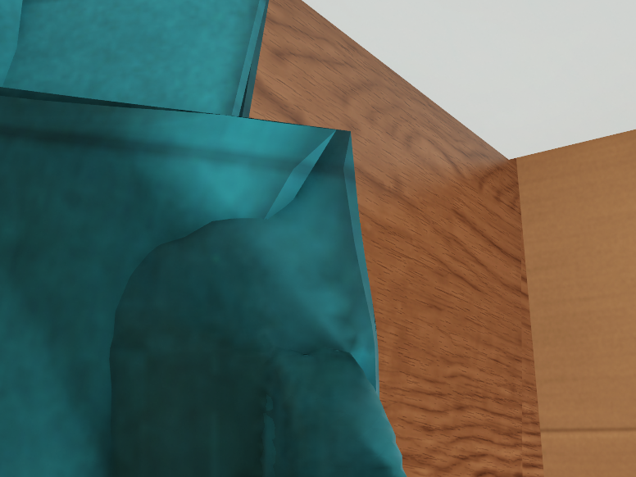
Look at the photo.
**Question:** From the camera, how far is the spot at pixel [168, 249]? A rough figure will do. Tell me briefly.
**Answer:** Around 5 inches.

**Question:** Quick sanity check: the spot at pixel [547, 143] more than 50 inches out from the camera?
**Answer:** no

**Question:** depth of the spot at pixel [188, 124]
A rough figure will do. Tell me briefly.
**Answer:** Roughly 5 inches from the viewpoint.

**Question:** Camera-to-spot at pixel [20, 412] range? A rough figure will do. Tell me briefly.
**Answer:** Around 5 inches.

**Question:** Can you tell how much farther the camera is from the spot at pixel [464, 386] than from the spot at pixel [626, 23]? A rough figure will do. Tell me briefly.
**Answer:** Estimated 4 inches.

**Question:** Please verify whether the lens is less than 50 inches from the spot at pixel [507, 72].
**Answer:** yes

